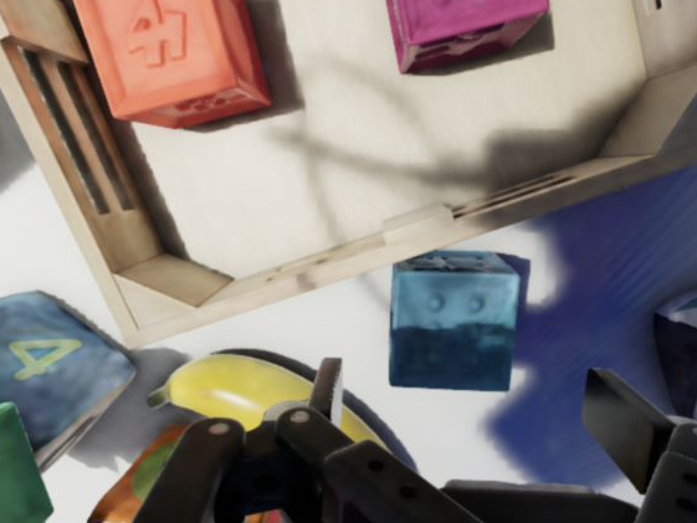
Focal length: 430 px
> Range to the orange toy block located at (186, 36) in inches? Format: JSON
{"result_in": 6.7}
> What's the depth of the spot at pixel (308, 122) in this frame in inches? Format: JSON
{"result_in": 8.7}
> What's the spatial distance between the blue toy block located at (466, 344) and the spot at pixel (444, 104) in inches? Format: JSON
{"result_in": 4.6}
> Of the spot at pixel (444, 104) and the spot at pixel (646, 521), which one is farther from the camera? Format: JSON
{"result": "spot at pixel (444, 104)"}
> Range to the blue toy block located at (466, 344) in inches? Format: JSON
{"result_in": 7.5}
